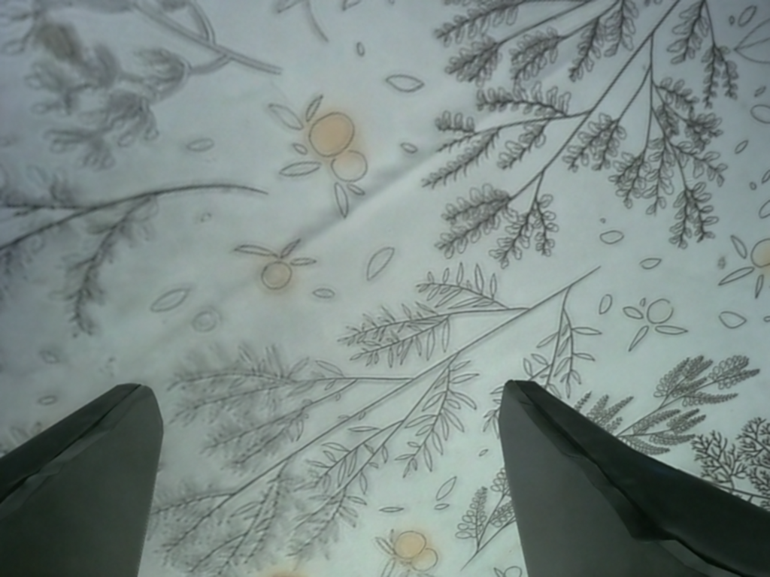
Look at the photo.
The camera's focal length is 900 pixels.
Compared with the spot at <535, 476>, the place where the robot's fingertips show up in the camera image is higher.
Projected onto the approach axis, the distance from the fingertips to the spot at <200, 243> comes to 9.3 cm.
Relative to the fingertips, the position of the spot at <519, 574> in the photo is lower.
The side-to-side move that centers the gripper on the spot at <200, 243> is 3.8 cm left.
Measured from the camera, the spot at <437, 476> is 28.0 cm away.
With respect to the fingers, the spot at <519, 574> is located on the right.
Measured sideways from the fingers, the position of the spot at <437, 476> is 2.8 cm right.
